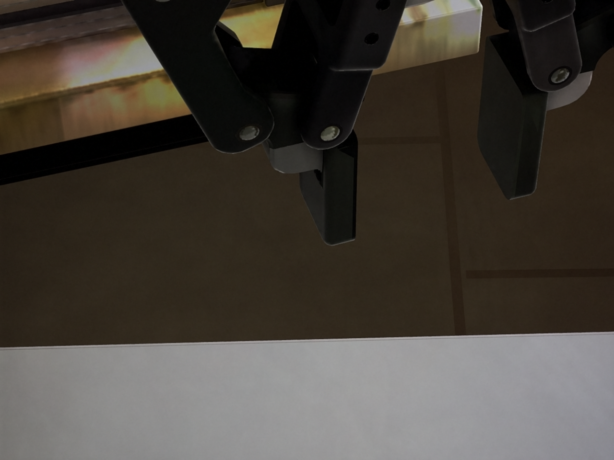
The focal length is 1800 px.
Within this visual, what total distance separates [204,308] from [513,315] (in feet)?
0.932

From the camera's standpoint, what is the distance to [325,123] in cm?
38.7

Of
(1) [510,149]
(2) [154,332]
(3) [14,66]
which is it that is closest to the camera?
(1) [510,149]

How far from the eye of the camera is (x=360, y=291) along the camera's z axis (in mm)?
1672

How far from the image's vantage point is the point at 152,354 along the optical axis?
67.5 centimetres

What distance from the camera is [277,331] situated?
5.382ft

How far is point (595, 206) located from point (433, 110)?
0.662 ft

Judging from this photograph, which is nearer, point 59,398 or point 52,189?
point 59,398

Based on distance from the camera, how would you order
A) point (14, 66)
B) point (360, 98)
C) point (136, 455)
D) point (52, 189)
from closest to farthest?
point (360, 98)
point (136, 455)
point (14, 66)
point (52, 189)

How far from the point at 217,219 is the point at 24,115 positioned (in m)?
0.961

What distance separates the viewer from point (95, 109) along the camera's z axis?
78.3cm

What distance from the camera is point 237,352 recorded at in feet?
2.216

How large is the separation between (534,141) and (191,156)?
4.535 ft

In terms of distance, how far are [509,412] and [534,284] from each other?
1.029m

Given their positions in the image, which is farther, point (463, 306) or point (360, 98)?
point (463, 306)

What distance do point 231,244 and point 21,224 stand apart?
0.673ft

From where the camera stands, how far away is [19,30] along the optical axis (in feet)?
2.560

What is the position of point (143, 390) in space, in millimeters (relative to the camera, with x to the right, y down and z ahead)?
(-60, 59, 664)

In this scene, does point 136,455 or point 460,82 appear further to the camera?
point 460,82

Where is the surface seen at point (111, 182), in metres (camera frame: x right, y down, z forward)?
(-0.192, -0.047, 1.767)

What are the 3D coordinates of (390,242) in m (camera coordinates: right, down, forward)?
(0.080, 0.012, 1.712)

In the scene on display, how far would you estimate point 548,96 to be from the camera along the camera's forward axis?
0.409m

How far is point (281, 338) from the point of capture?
163.5 centimetres
